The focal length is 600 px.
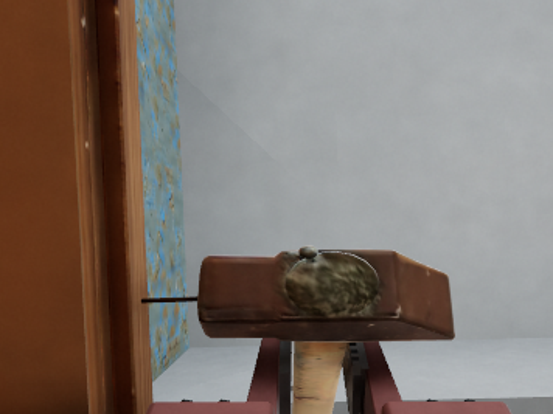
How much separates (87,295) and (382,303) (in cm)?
7.1

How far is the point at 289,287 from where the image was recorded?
148mm

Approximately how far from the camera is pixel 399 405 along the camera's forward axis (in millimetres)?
122

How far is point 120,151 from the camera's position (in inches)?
5.89

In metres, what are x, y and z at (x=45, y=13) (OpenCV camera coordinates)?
(-0.052, -0.044, 0.140)

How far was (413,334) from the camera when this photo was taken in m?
0.156

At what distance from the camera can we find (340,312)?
0.144 m

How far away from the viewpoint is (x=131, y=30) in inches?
6.30

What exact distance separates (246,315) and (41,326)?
0.156ft

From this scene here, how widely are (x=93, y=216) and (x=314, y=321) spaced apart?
60 millimetres

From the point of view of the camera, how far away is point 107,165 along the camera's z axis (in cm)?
15.0

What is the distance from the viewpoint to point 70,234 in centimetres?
13.9

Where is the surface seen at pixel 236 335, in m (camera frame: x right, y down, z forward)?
(-0.010, 0.034, 0.158)

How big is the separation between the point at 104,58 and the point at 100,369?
76mm
